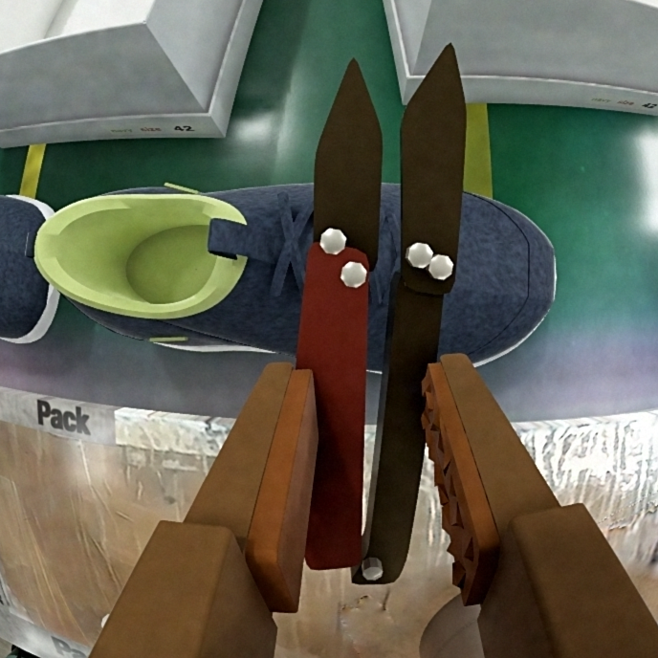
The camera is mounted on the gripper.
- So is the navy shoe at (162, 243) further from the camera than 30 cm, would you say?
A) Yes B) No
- B
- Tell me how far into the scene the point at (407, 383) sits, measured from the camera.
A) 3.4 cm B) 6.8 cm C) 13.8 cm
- B
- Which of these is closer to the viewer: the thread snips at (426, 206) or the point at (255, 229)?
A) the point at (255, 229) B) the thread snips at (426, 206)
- B
